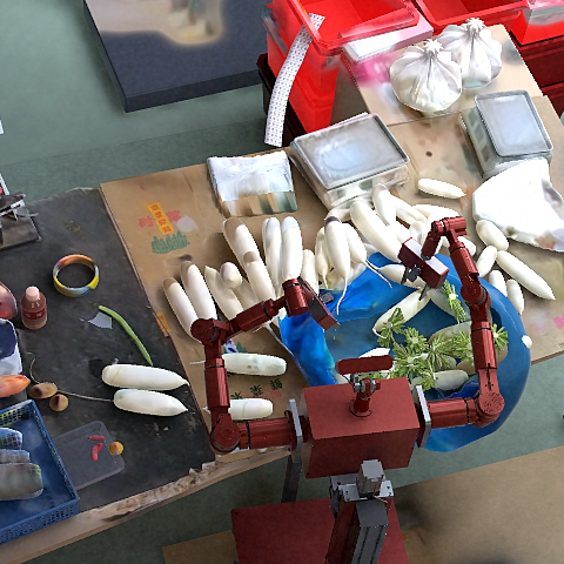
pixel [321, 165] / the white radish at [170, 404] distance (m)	1.07
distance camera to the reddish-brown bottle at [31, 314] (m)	4.44
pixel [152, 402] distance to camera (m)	4.31
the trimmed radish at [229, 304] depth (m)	4.55
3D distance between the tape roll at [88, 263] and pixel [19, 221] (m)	0.29
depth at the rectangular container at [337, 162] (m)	4.90
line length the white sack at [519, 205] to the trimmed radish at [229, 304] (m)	1.08
